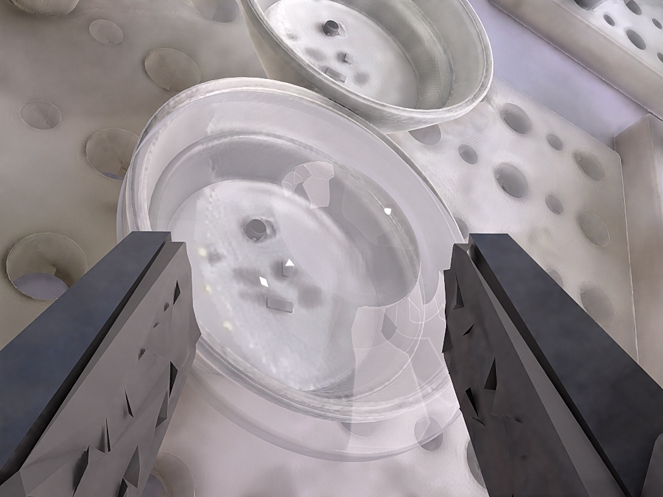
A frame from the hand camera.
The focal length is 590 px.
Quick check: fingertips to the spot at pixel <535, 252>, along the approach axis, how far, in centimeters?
Roughly 26.9cm.
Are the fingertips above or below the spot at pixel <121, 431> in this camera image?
In the camera image, the fingertips are above the spot at pixel <121, 431>.
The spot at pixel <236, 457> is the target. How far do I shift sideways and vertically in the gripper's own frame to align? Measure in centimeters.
You'd move 3.4cm left and 12.6cm down.
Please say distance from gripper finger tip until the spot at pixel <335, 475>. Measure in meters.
Around 0.188m, I'd say.
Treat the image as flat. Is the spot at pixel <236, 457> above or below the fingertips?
In the image, the spot at pixel <236, 457> is below the fingertips.
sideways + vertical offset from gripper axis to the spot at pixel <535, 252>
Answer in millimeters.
The gripper should go 126mm right and 106mm down.
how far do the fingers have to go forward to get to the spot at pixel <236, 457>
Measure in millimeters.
115mm or so.
